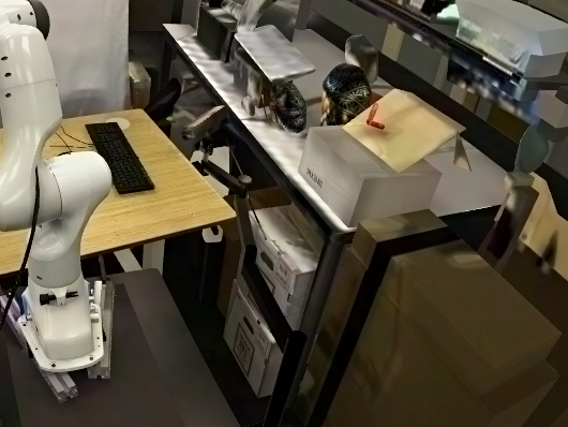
> how much further back is the black keyboard @ (120,151) compared to the large carton @ (378,369)
I need it in feet. Format: JSON
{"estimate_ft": 1.1}
> depth of the white carton @ (364,182)
I need it in feet. Format: JSON
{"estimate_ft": 4.8}
> Please verify whether the lens is less than 7ft from the spot at (120,248). Format: JSON
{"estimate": true}
> From the camera's point of view, is the spot at (36,185) more than 2.1ft away? Format: JSON
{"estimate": true}
